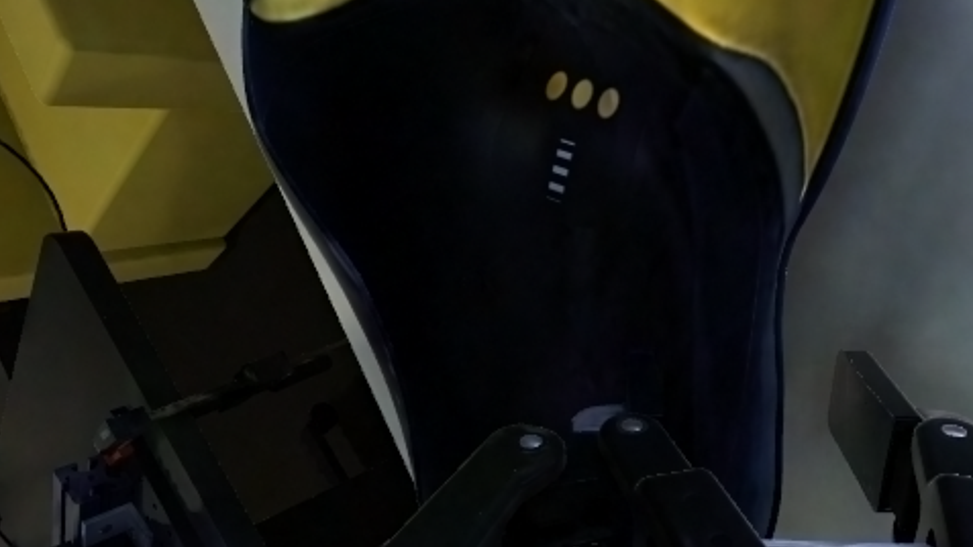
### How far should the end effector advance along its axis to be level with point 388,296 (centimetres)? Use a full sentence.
Projected onto the approach axis, the distance from the fingertips to point 388,296 comes to 8.5 centimetres.

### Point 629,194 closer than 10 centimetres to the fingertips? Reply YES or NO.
YES

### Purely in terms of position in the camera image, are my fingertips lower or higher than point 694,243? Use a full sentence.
The fingertips are lower in the camera image.

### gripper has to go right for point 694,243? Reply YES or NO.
NO

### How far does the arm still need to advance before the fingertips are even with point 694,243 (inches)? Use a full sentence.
Along where the gripper points, the separation between its tips and point 694,243 is 0.9 inches.

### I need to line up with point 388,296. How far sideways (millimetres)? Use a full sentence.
The left/right displacement of point 388,296 relative to the tool tip is 119 millimetres to the left.

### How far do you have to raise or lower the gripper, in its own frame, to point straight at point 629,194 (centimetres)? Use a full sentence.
In gripper coordinates, the vertical correction needed to align with point 629,194 is 3.8 centimetres up.

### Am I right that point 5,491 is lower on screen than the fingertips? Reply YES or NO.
YES.

